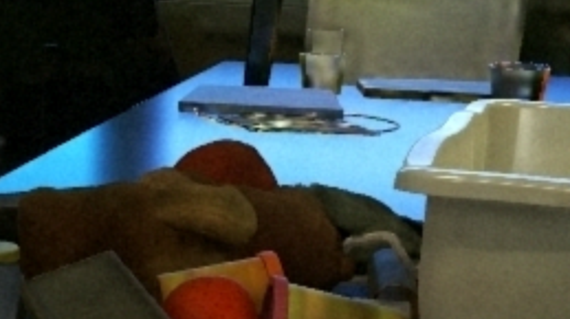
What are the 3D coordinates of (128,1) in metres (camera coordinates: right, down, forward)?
(-0.064, -0.065, 0.522)

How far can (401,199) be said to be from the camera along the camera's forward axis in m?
1.093

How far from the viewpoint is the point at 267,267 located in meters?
0.606

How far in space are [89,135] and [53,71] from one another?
2.982 feet

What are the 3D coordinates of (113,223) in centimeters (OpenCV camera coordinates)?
(-8.5, 3.2, 63.3)

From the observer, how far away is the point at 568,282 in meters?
0.555

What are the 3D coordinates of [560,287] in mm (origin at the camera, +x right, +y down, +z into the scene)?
(115, 54, 556)

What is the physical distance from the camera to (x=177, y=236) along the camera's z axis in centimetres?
64.5

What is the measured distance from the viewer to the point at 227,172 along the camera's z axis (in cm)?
80.6

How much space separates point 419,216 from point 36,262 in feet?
1.472

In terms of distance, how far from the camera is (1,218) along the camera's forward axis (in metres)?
0.811

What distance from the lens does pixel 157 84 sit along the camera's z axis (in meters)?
2.295

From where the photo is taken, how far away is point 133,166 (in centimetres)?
119.4

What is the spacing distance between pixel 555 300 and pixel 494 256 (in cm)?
3.1

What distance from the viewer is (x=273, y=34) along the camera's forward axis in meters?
2.050

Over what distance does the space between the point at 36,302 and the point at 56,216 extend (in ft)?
0.236
